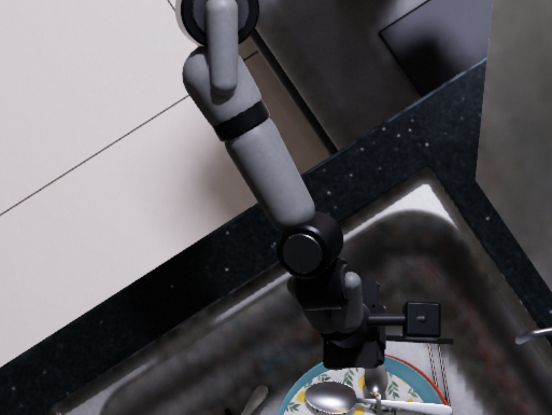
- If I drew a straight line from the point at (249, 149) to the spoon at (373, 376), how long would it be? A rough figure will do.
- 0.5 metres
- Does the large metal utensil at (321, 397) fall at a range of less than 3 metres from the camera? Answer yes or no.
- No
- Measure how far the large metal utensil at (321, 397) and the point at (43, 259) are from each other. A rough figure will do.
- 0.9 metres
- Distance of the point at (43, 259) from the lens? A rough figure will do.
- 4.4 metres
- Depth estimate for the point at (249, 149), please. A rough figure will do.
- 3.2 metres
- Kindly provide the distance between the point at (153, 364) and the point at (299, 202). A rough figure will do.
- 0.4 metres
